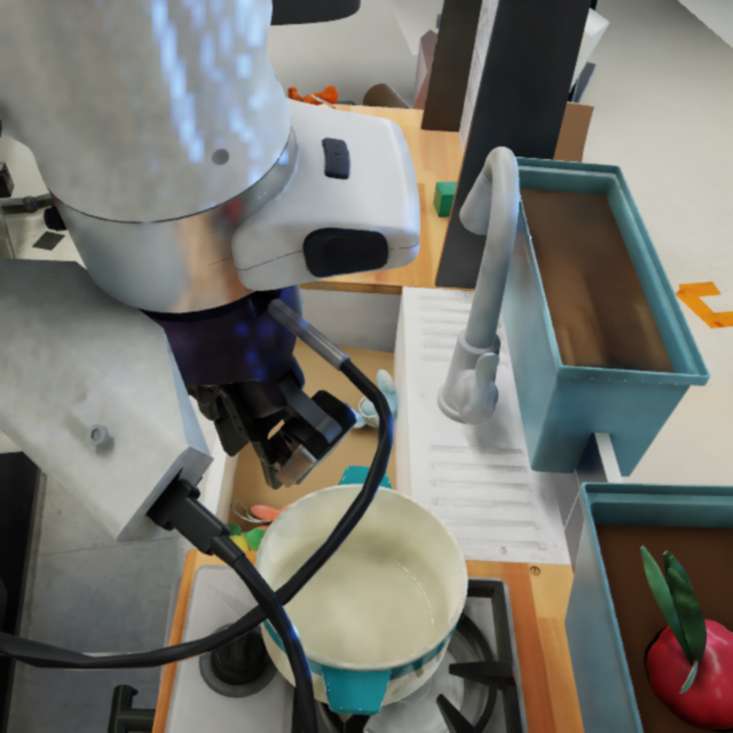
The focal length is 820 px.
Quick check: how far is the blue planter @ [629, 318] from the tap spout @ [487, 213]? 6.0 inches
How far does the radish @ [700, 678] sit from point [92, 549]? 41.4 inches
I'd like to know how much farther the tap spout @ [487, 213] is than the radish @ [700, 678] from where the camera is. 11.8 inches
delta depth point [415, 462] vs point [143, 8]? 18.0 inches
Check whether the distance from the camera to the blue planter @ [629, 318] is below 40 inches. yes
I need to know if point [276, 514] is closer than 60 inches to the camera. yes
